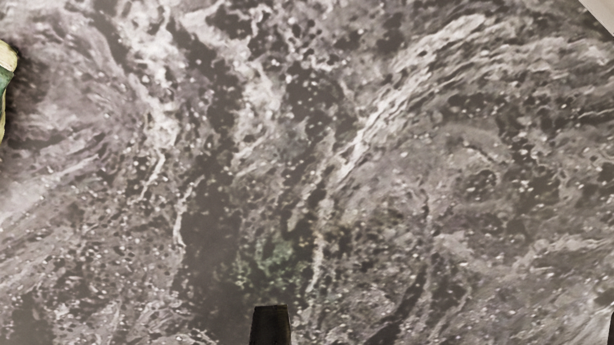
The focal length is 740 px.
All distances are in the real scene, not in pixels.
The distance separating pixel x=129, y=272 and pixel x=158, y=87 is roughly 9 cm.
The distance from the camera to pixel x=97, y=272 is 30 cm.
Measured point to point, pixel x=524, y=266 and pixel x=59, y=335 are 20 cm apart.
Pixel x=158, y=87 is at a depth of 25 cm.
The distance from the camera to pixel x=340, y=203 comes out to 27 cm.
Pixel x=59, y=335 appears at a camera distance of 32 cm.
